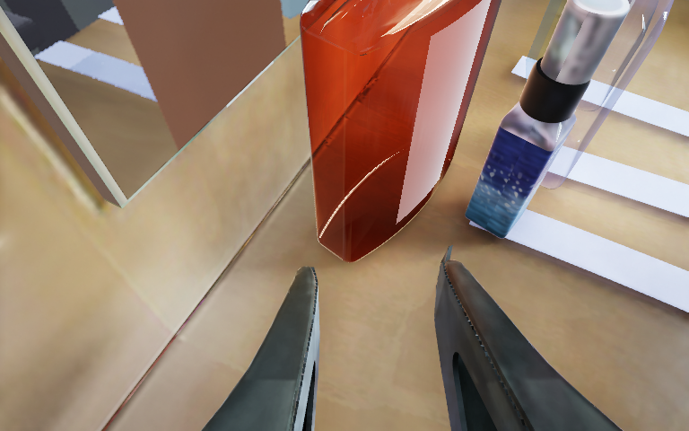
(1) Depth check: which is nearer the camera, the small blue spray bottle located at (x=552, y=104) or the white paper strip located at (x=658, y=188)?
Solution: small blue spray bottle
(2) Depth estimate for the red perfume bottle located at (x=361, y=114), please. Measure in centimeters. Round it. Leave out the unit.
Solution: 10
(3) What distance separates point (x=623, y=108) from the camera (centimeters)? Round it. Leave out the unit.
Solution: 20
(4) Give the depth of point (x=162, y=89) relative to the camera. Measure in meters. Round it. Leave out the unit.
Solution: 0.09
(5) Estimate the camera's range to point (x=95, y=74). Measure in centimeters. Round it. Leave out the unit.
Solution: 7
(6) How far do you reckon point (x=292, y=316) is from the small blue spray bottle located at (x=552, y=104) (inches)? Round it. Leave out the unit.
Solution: 3
